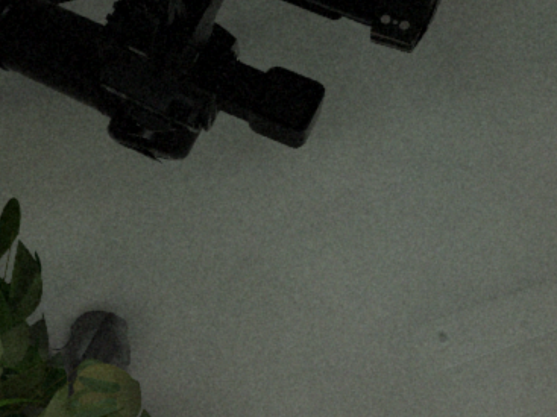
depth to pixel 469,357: 1.29 m
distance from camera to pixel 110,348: 1.22 m
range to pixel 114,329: 1.22 m
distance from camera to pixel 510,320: 1.31 m
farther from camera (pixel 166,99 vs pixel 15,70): Pixel 15,70
